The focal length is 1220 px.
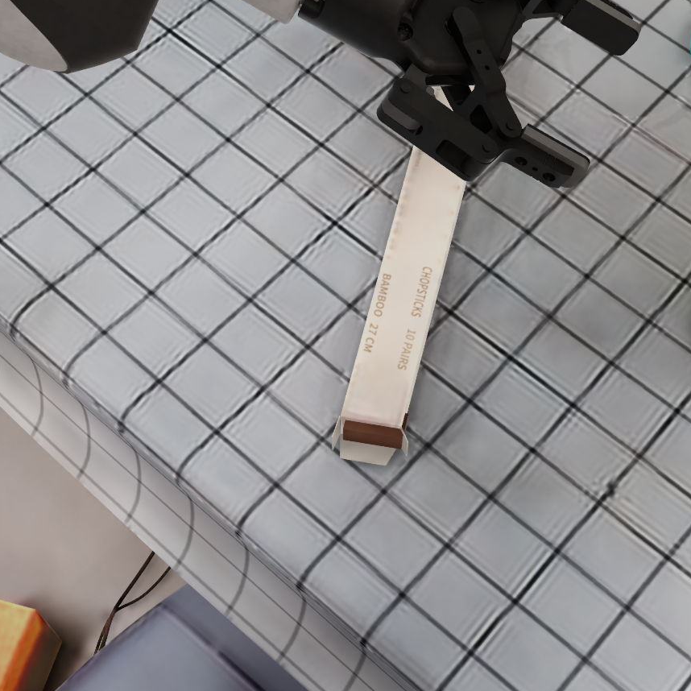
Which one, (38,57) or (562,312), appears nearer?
(38,57)

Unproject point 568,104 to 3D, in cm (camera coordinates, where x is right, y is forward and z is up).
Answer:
(15.0, 81.9, 16.2)

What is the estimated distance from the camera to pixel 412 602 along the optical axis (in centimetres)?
66.6

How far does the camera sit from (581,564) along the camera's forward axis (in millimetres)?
676

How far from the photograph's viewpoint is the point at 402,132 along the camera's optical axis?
0.591 meters

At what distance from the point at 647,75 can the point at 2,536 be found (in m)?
0.900

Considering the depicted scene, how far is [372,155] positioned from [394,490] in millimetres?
232

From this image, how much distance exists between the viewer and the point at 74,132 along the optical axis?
31.79 inches

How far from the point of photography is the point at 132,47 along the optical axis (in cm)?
50.5

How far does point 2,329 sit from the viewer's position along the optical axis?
30.04 inches

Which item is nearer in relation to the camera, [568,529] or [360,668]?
[568,529]

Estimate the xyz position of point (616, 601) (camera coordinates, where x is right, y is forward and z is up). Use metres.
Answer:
(0.148, 0.666, -0.140)

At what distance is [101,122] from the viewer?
0.811 meters

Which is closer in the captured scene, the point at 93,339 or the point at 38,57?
the point at 38,57

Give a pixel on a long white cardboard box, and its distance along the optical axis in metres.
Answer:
[379, 415], 0.687 metres

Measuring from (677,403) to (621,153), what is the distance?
0.180 metres

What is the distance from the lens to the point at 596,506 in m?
0.691

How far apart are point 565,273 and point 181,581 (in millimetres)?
742
